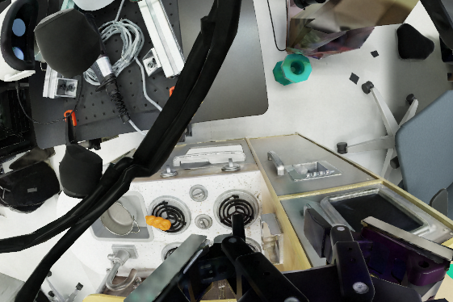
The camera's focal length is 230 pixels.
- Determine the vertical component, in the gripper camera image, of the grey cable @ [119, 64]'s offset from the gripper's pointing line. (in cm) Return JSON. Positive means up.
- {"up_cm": 19.7}
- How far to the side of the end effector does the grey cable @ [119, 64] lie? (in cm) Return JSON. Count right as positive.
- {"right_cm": -25.2}
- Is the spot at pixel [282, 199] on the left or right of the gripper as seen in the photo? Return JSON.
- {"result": "right"}
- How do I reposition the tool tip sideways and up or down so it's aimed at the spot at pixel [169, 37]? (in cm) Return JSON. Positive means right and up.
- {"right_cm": -14.0, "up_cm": 23.0}
